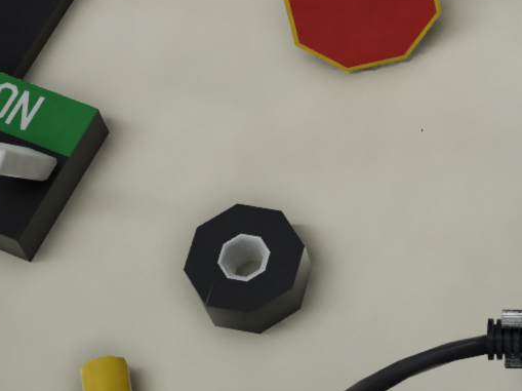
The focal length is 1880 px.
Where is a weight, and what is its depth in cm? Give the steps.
Position in the image: (224, 292)
Edges: (216, 215), (281, 321)
Size in pixels = sqrt((281 - 216)**2 + (321 - 215)**2) = 124 px
True size ~ 4.8 cm
Depth = focal length * true size / size in pixels = 1880 * 4.8 / 124 = 72.8 cm
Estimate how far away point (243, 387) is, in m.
0.719
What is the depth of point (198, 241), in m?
0.731
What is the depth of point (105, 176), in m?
0.774
